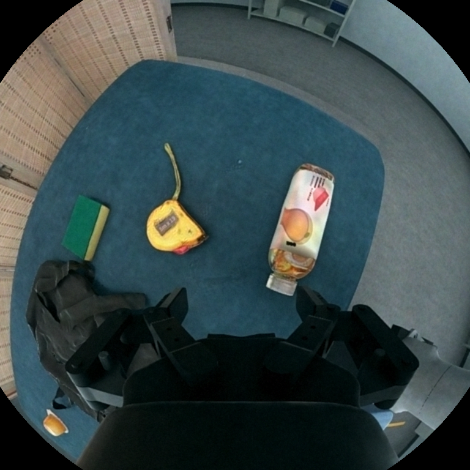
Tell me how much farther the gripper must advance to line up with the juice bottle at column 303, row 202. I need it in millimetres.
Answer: 99mm from the fingertips.
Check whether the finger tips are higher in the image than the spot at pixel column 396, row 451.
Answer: Yes.
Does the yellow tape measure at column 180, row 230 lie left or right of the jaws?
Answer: For the yellow tape measure, it's left.
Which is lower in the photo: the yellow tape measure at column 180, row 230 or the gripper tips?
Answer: The gripper tips are lower in the photo.
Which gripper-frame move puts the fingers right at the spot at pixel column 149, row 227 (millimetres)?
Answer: About 129mm to the left, 46mm up and 106mm forward.
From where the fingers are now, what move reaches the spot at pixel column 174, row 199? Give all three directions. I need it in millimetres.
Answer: Head 100mm to the left, 86mm up and 134mm forward.
